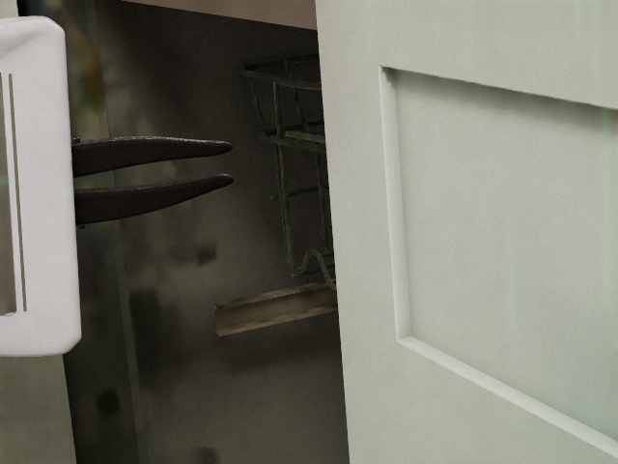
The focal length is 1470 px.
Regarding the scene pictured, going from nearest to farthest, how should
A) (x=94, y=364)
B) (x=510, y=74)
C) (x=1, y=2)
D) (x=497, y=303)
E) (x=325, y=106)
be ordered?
(x=510, y=74) → (x=497, y=303) → (x=325, y=106) → (x=1, y=2) → (x=94, y=364)

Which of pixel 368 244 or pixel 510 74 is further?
pixel 368 244

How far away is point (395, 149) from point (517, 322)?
10.1 centimetres

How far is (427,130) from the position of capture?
0.581m

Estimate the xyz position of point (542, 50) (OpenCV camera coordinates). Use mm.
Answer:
(77, -60, 487)

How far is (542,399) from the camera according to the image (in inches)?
21.06

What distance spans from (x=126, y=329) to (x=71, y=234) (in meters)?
0.282

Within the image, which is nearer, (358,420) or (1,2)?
(358,420)

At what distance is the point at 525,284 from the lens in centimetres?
53.2

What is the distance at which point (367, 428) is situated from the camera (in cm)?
66.3

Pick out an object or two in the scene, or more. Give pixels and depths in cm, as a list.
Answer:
- dishwasher rack (287, 234): 106.2 cm

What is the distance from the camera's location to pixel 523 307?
53.6cm

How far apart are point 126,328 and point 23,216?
0.302 metres

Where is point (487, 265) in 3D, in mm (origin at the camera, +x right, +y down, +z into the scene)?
(67, 13, 555)

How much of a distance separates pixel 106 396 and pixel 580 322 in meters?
0.708

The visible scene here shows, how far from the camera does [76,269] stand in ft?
2.884

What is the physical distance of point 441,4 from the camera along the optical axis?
1.780 ft

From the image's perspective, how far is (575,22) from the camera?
46.8 centimetres
